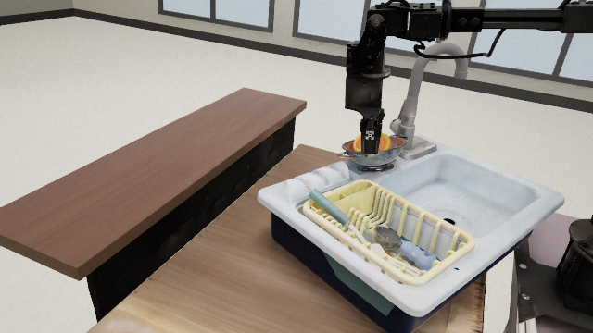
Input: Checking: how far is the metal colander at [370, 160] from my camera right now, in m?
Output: 0.644 metres.
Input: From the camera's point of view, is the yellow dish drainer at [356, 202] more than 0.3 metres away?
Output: Yes.
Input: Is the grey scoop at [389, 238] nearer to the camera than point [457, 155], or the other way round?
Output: The grey scoop at [389, 238].
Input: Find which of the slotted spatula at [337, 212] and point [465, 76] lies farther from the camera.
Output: Point [465, 76].
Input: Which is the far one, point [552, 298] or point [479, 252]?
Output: Point [552, 298].
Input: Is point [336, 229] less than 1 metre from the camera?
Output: Yes.
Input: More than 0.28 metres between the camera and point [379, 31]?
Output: Yes.
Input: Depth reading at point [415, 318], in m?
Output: 0.471 metres.
